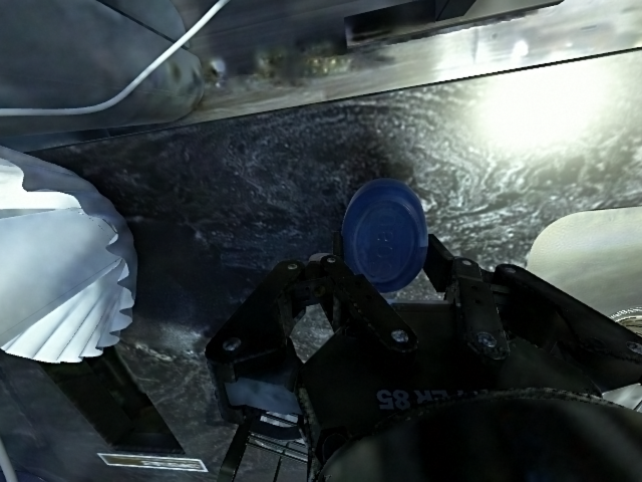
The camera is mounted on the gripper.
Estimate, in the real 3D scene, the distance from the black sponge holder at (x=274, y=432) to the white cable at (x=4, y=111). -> 18.8 inches.
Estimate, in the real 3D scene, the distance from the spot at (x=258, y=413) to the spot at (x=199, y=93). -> 44.0 inches.
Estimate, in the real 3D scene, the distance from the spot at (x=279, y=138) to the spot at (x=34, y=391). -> 19.2 inches.
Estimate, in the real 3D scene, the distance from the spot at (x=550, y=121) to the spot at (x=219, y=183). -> 8.7 inches.
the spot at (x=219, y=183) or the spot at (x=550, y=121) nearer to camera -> The spot at (x=550, y=121).
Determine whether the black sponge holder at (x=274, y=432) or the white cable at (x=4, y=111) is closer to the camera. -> The black sponge holder.
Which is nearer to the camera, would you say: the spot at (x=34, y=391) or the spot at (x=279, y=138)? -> The spot at (x=279, y=138).
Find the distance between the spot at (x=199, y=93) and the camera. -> 36.6 inches.
